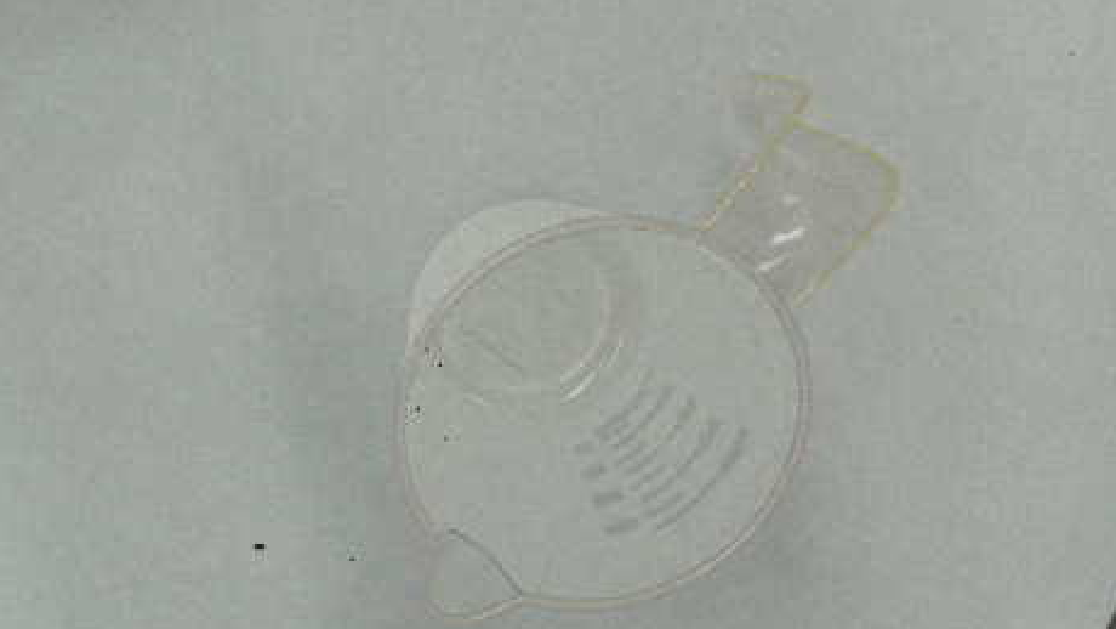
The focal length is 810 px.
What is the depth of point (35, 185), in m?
0.219
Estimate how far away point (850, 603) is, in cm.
28.0
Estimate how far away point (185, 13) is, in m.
0.210
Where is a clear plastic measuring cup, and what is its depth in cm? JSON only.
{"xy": [661, 440], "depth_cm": 21.0}
